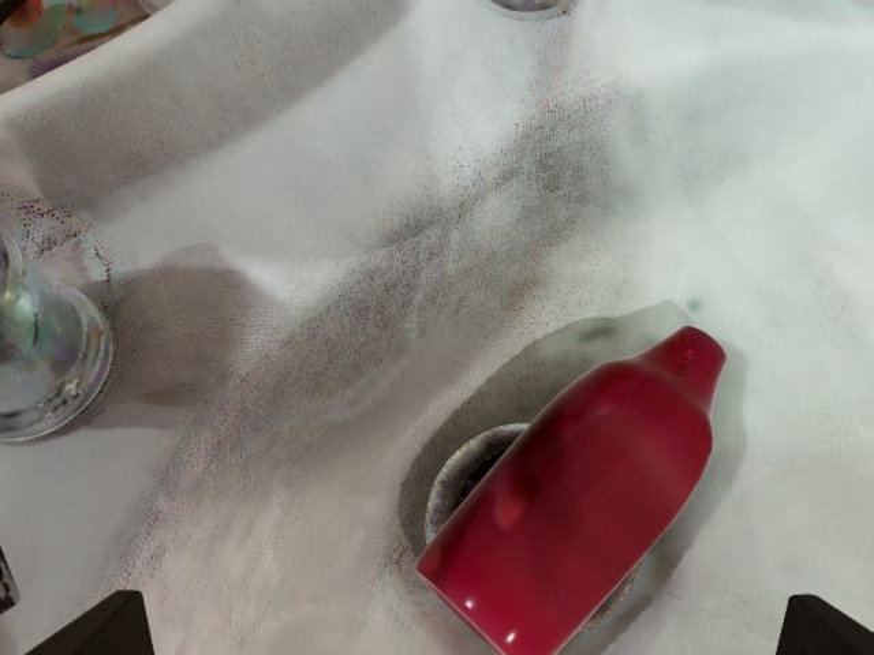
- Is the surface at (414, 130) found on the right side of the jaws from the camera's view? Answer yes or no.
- no
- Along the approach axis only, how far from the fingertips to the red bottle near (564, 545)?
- Approx. 207 millimetres.
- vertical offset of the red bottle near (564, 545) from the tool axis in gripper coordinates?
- 162 millimetres down.
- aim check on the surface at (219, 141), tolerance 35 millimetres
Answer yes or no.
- no
